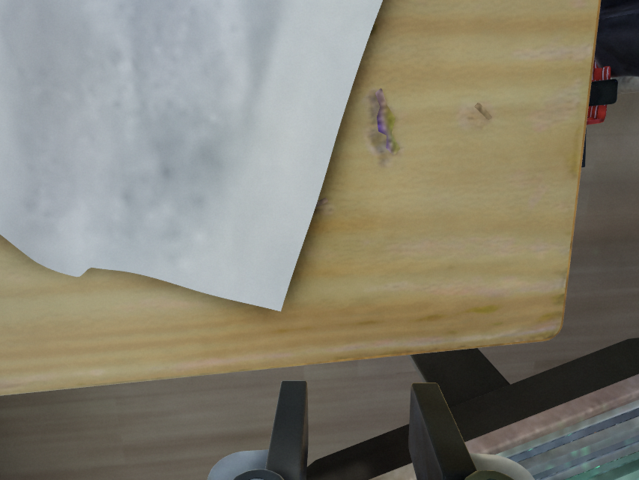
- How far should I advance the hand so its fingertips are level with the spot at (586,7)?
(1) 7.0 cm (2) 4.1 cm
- 1
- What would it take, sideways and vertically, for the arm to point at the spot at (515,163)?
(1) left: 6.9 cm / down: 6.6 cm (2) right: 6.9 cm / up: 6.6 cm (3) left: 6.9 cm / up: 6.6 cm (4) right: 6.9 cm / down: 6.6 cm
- 2
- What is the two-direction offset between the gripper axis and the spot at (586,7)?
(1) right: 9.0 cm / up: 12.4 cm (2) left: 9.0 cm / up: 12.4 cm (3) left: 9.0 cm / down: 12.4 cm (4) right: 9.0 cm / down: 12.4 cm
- 1
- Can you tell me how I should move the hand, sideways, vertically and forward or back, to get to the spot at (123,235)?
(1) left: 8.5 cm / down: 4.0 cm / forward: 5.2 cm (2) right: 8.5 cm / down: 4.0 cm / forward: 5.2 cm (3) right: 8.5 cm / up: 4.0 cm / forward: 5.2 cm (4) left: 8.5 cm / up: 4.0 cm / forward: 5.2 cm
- 4
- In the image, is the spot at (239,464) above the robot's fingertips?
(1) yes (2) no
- 2
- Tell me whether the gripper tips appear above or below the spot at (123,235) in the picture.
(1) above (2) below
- 2
